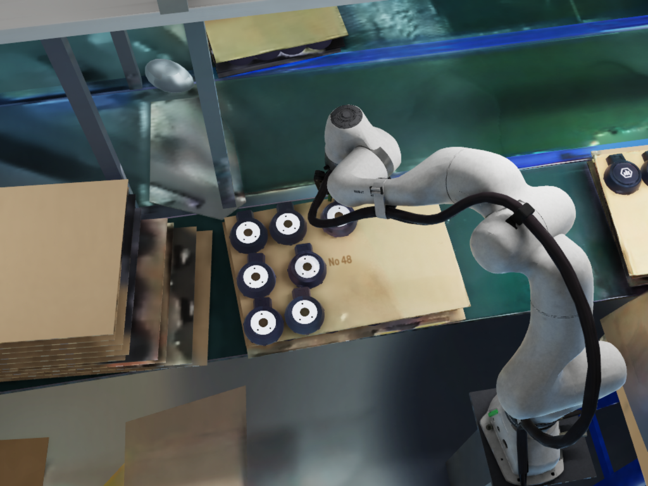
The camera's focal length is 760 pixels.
As the crow flies, the uncapped housing seen at (x=303, y=296) to the round housing seen at (x=239, y=238) is 0.22 m.
Looking through the camera, the uncapped housing seen at (x=303, y=296) is about 1.79 m away.
The vector from point (x=101, y=31) to point (x=251, y=162) has a length of 1.01 m.
Straight-line distance, point (x=347, y=27) to point (x=314, y=54): 0.15 m.
Measured from the camera, point (x=539, y=72) is 2.23 m away.
Out of point (x=101, y=31) and point (x=391, y=26), closest to the camera is point (x=101, y=31).
The distance between the camera and the round housing seen at (x=239, y=238) comes out to 1.85 m.
